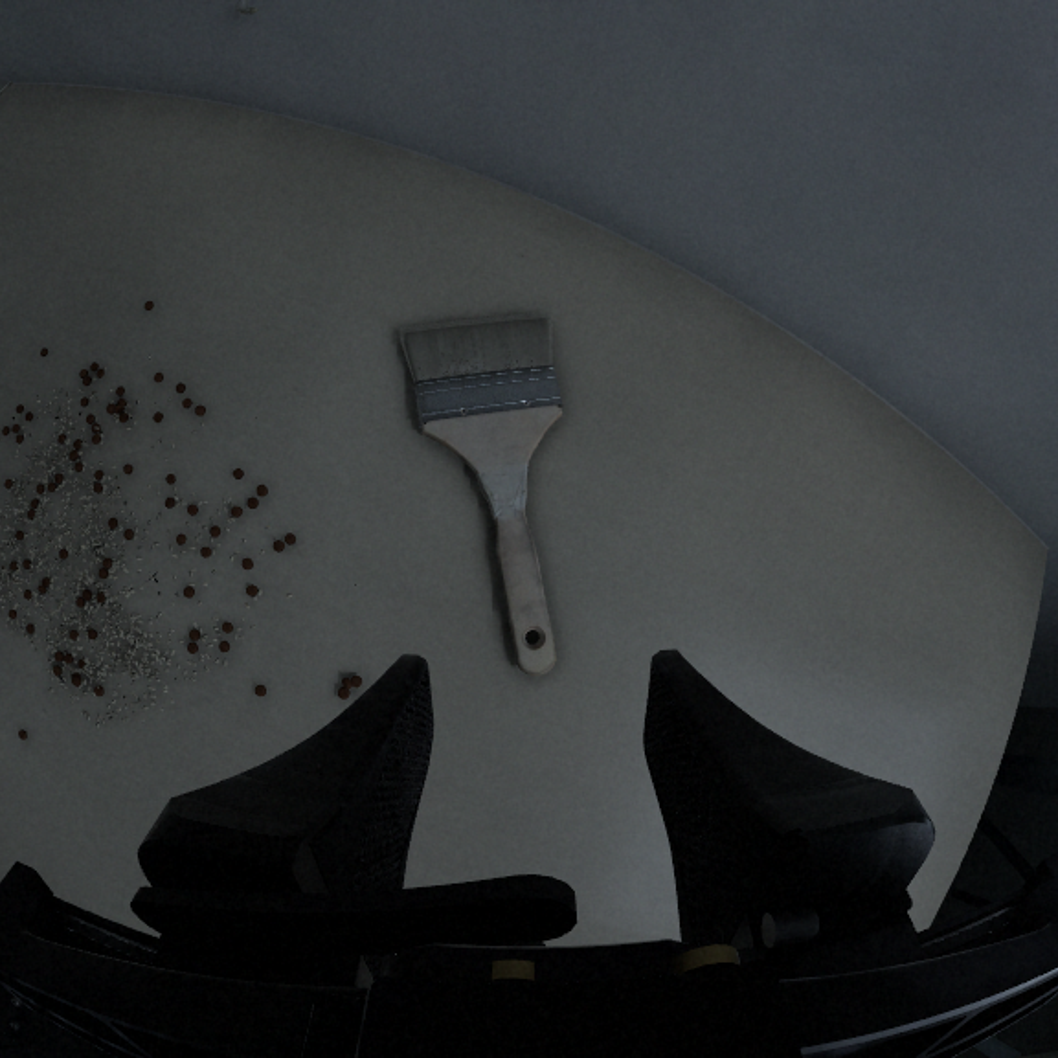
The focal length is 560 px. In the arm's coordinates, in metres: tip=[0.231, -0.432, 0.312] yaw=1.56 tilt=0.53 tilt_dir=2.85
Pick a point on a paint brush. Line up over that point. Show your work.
Paint brush: at (463, 368)
Spot straight below the gripper: (475, 644)
Offset right in the picture ≈ -0.009 m
Offset up in the picture ≈ 0.173 m
Picture right, in the arm's axes = (cos(yaw), sin(yaw)) = (cos(1.56), sin(1.56)) = (0.011, 1.000)
Picture up, in the arm's axes = (-sin(yaw), cos(yaw)) = (-1.000, 0.011)
Move = offset right × picture right + offset up × picture up = -0.009 × (0.011, 1.000) + 0.173 × (-1.000, 0.011) = (-0.173, -0.007) m
Target = tip + move = (0.231, -0.432) + (-0.173, -0.007) = (0.058, -0.439) m
Length of the move = √((-0.173)² + (-0.007)²) = 0.173 m
Lined up before moving (within 0.02 m)? 0.173 ≥ 0.02, so no
